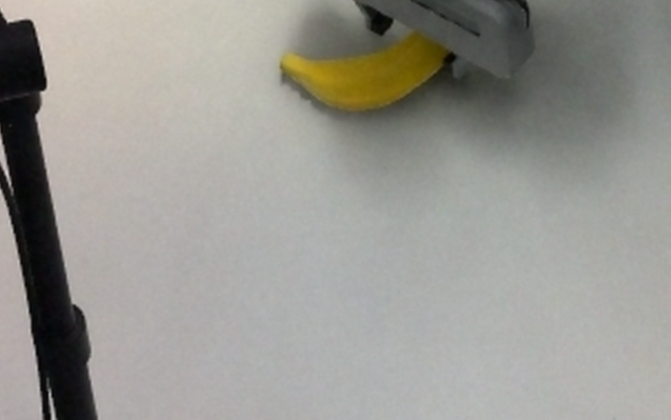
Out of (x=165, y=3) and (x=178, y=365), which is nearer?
(x=178, y=365)

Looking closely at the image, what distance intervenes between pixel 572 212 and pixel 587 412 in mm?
179

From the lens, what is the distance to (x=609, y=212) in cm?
249.2

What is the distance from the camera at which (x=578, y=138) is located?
2.532m

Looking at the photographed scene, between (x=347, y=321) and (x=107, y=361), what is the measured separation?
7.18 inches

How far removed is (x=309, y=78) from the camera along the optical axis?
254.9cm

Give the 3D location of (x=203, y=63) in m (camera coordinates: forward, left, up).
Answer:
(2.588, 0.105, 0.117)

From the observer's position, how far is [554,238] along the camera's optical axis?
2.481m

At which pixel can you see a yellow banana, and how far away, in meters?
[356,78], 2.532 meters

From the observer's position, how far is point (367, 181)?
2.517 meters

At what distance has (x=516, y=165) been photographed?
2.520 m

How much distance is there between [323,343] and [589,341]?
20.0cm

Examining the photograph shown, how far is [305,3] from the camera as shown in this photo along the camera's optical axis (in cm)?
261.8

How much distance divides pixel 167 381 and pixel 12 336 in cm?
12.6

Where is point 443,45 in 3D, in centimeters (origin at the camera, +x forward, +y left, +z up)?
(251.0, -8.3, 12.7)

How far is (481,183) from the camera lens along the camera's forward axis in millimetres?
2512
